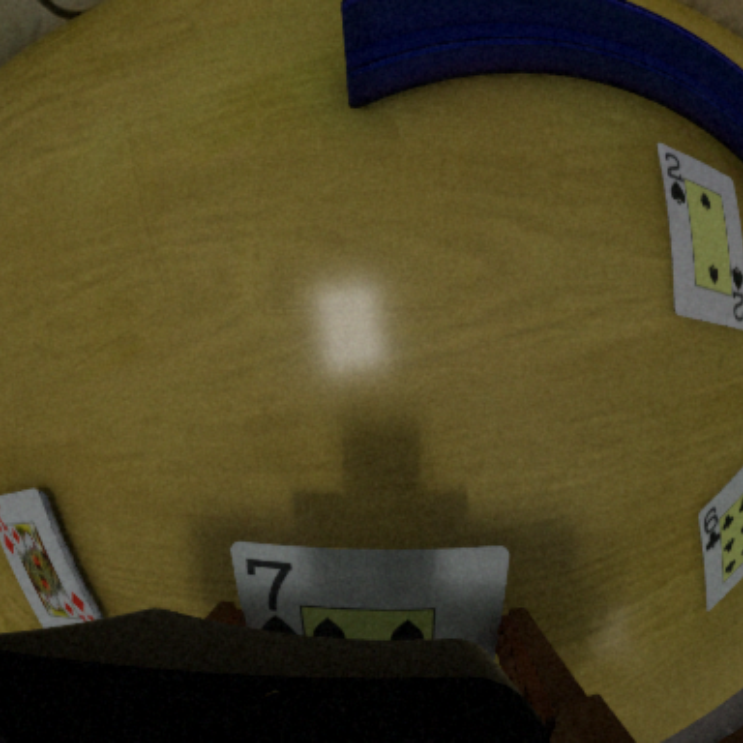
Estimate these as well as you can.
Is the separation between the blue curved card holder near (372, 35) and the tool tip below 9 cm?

no

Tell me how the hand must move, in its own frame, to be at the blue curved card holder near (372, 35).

left by 0.2 cm, then up by 18.3 cm, then forward by 2.5 cm

